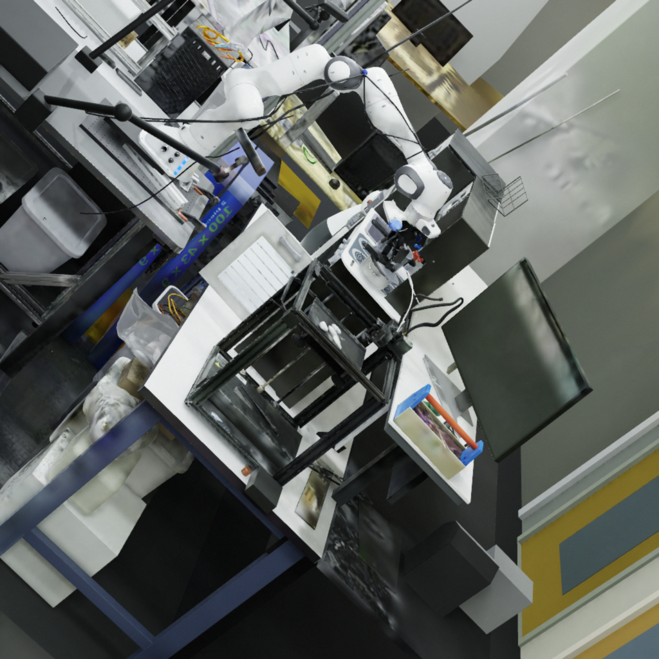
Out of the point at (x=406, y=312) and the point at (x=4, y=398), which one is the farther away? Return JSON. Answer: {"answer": "point at (x=4, y=398)"}
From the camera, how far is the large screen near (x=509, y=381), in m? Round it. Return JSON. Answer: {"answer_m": 4.0}
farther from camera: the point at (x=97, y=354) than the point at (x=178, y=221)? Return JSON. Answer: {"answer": true}
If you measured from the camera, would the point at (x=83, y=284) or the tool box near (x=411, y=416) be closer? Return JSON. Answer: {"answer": "tool box near (x=411, y=416)"}
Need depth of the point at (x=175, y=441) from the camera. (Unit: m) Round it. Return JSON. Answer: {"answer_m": 4.4}
